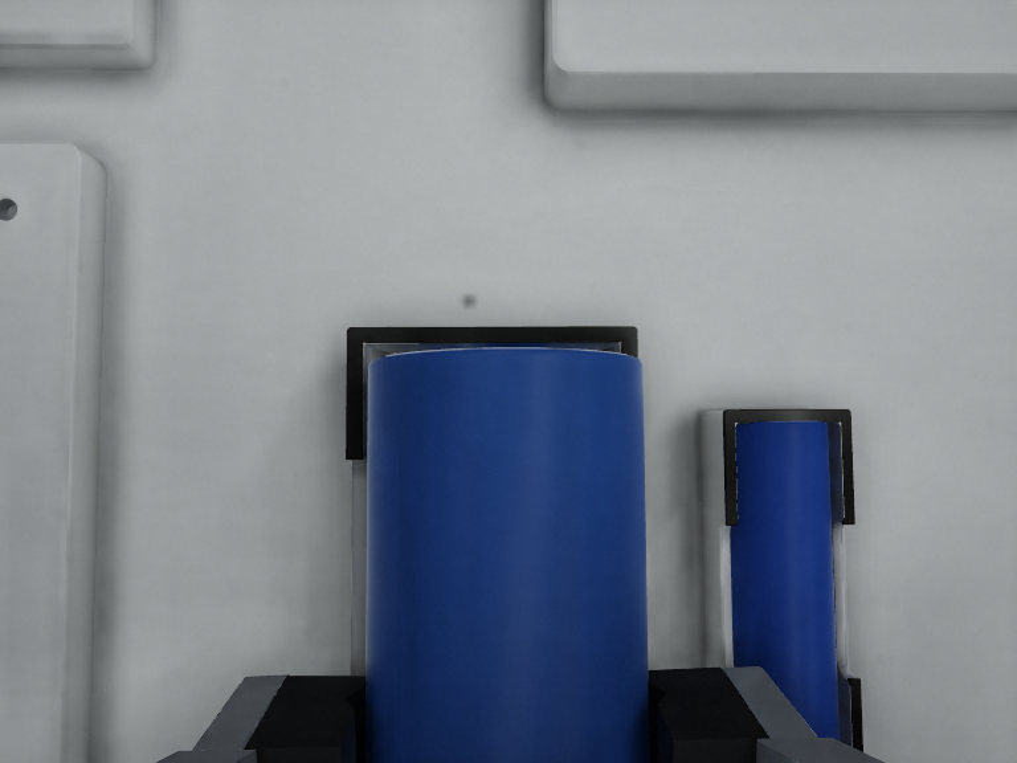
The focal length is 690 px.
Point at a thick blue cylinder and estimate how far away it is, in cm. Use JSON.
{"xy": [511, 460], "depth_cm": 6.9}
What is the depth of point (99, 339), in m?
0.11
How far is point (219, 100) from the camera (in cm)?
11.4
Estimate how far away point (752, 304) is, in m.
0.11
